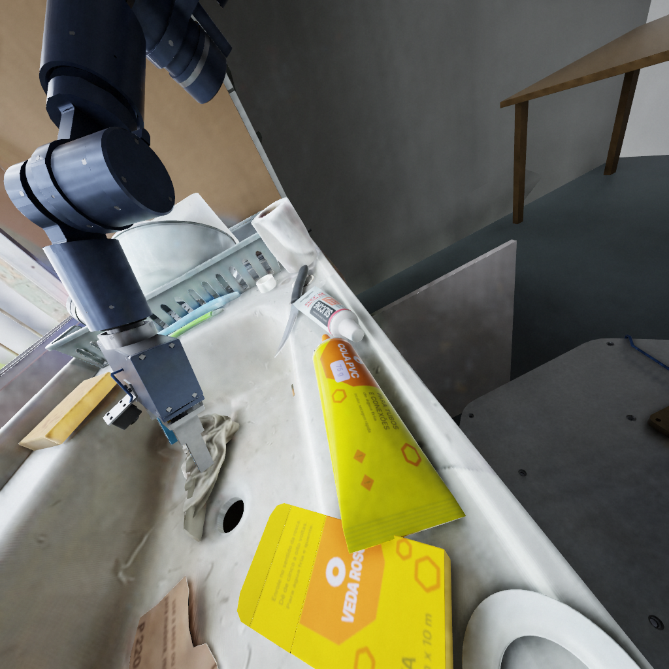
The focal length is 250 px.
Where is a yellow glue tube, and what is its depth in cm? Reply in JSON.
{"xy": [386, 479], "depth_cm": 12.0}
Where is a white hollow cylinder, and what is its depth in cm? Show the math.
Pixel: (291, 245)
Opposite edges: (269, 248), (304, 225)
Size in pixels = √((304 − 269)² + (248 − 225)²) = 42 px
True size ≈ 7.0 cm
Distance = focal length × true size ÷ size in pixels = 250 × 7.0 ÷ 42 = 41.7 cm
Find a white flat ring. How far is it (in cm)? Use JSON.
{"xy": [504, 617], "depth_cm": 8.6}
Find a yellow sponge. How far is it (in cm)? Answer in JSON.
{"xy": [68, 418], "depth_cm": 34.5}
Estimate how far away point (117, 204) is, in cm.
20.4
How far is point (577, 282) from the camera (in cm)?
124.0
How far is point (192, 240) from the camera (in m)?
0.422
